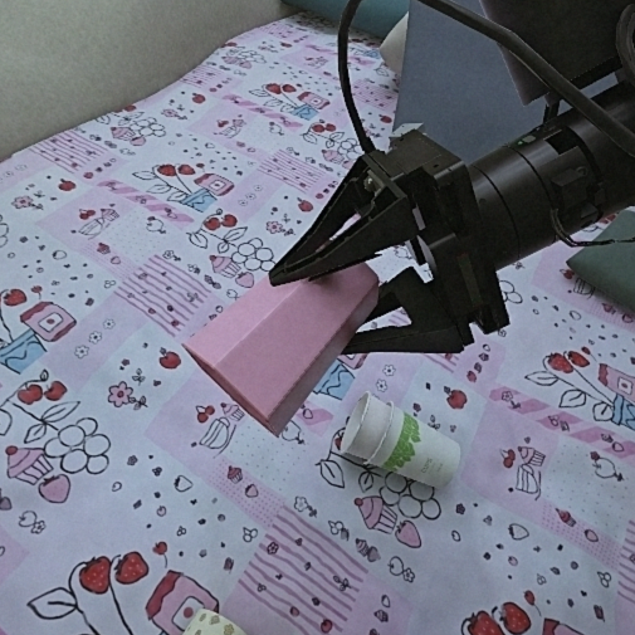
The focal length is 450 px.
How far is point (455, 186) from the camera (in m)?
0.189
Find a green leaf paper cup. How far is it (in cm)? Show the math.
Position in the image: (431, 464)
Endpoints: (383, 435), (457, 467)
Apparent size = √((457 - 383)² + (467 - 435)²) = 81 px
True size ≈ 8.4 cm
Depth = focal length × true size / apparent size = 450 × 8.4 / 81 = 46.7 cm
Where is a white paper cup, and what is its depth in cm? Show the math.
Position in the image: (370, 436)
Endpoints: (352, 455), (379, 401)
Apparent size = √((379 - 352)² + (455 - 401)²) = 60 px
True size ≈ 6.3 cm
Depth = focal length × true size / apparent size = 450 × 6.3 / 60 = 47.2 cm
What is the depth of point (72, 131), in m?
0.786
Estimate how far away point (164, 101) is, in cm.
86.8
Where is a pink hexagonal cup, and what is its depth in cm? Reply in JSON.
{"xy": [273, 360], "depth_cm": 21.5}
